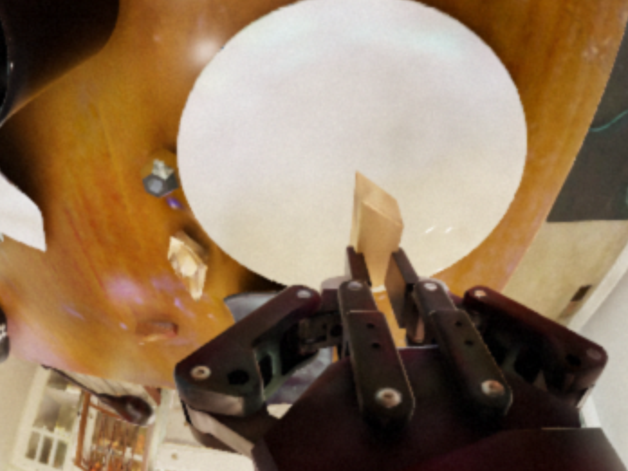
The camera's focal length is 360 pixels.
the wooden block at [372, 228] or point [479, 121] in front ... The wooden block at [372, 228].
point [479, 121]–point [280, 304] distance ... 16.7 centimetres.
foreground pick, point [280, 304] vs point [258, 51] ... Point [280, 304].
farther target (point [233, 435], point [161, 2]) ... Point [161, 2].
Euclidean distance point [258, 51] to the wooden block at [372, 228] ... 10.9 centimetres.
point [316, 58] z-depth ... 18.1 centimetres.
